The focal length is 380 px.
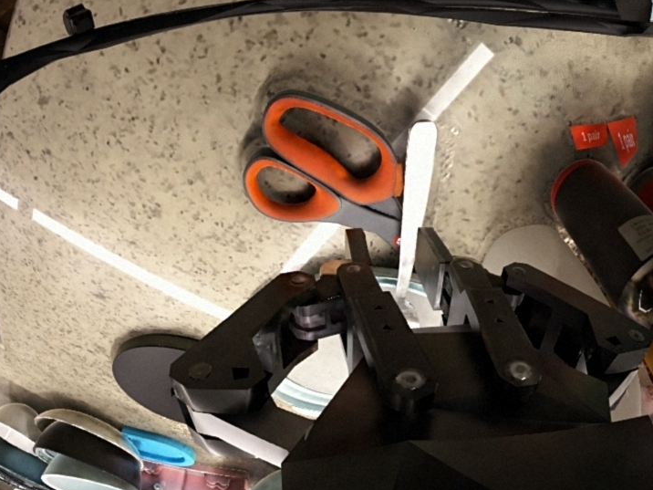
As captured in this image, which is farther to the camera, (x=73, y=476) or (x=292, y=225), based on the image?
(x=73, y=476)

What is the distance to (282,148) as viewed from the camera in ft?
0.56

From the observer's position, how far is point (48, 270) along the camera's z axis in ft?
0.80

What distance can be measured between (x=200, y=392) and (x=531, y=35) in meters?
0.20

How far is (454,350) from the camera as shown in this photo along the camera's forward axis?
89 millimetres

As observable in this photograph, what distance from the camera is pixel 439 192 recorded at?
0.670ft

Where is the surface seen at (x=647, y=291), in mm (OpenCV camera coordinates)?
(139, 20, 120)

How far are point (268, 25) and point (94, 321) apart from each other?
0.903 feet

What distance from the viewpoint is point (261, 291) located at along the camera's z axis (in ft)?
0.37

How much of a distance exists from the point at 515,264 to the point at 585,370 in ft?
0.16

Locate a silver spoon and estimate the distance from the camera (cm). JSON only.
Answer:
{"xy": [422, 172], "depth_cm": 17.4}

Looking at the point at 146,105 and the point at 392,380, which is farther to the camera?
the point at 146,105

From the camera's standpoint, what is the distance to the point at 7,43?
0.14m

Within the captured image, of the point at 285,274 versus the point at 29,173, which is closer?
the point at 285,274

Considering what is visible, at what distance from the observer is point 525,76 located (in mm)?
160

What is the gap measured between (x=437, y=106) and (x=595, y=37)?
10.1 cm

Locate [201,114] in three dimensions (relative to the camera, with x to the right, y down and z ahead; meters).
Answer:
(-0.064, -0.066, 0.176)

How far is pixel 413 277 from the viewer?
0.743ft

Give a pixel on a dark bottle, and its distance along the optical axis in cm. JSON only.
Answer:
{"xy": [625, 256], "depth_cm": 13.3}
